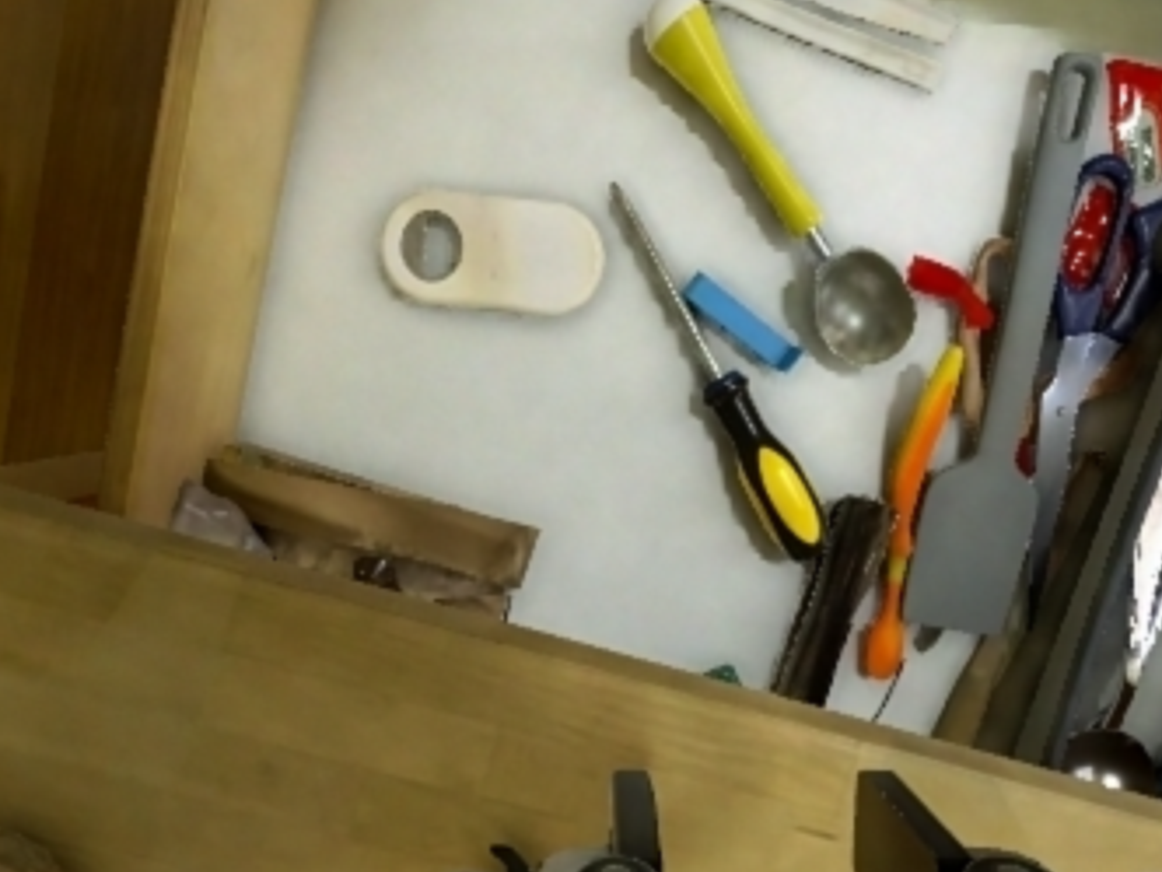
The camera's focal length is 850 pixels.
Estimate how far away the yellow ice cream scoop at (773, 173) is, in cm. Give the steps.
True size ≈ 18.4 cm
Opposite edges: (658, 0), (895, 357)
Size in the image = √((895 - 658)² + (357 - 0)²) = 429 px
Distance = focal length · true size / size in the image = 850 · 18.4 / 429 = 36.5 cm
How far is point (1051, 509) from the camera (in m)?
0.408
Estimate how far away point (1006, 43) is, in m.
0.378
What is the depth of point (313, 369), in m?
0.410
